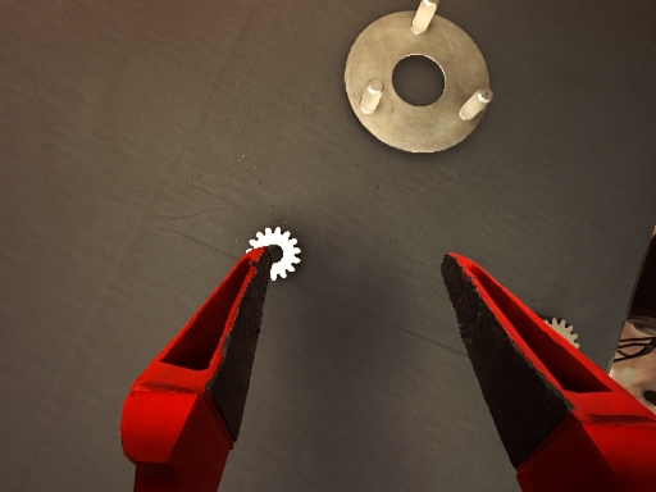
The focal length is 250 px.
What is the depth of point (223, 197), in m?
0.224
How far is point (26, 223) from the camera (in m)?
0.211
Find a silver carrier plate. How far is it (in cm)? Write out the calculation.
Location: (443, 53)
Endpoints: (367, 26), (463, 139)
Size in pixels = √((463 - 367)² + (139 - 26)²) = 148 px
Real size ≈ 13.7 cm
Depth = focal length × real size / size in pixels = 250 × 13.7 / 148 = 23.1 cm
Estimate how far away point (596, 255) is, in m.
0.244
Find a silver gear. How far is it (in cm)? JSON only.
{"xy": [276, 273], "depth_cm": 19.7}
